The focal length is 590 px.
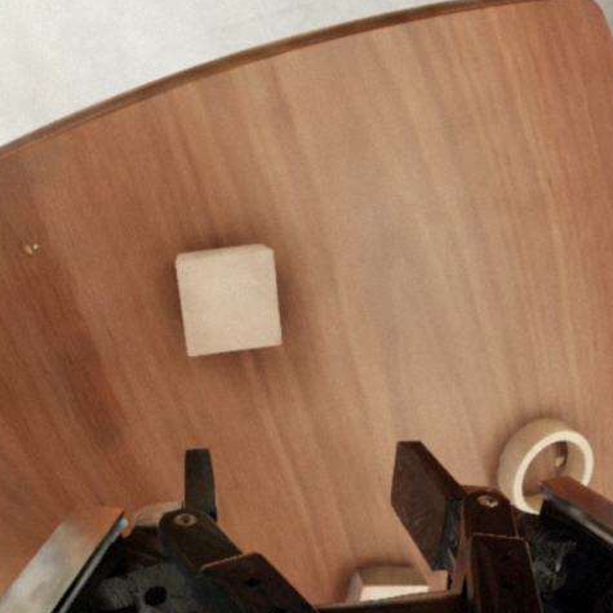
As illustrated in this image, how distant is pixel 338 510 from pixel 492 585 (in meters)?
0.140

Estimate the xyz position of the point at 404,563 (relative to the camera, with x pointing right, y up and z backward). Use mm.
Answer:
(44, -108, -232)

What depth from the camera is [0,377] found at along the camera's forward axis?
0.187 m

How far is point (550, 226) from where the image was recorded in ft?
0.712

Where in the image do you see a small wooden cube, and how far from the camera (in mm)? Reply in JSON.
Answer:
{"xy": [236, 296], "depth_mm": 169}

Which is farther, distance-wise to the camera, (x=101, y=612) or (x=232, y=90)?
(x=232, y=90)

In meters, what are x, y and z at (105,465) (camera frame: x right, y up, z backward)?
(-0.073, -0.057, -0.200)

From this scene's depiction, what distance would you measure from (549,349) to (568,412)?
0.032 metres

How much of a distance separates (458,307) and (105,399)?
0.436 feet

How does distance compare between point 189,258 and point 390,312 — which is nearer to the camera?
point 189,258

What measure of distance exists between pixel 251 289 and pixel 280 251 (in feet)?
0.111

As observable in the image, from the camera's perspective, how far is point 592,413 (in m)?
0.237

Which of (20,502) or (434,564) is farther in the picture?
(20,502)

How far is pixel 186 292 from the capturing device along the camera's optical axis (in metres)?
0.166

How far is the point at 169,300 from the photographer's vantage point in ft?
0.638

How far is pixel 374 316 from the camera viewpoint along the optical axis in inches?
8.25

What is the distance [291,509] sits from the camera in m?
0.217

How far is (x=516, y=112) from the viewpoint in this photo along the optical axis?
0.678ft
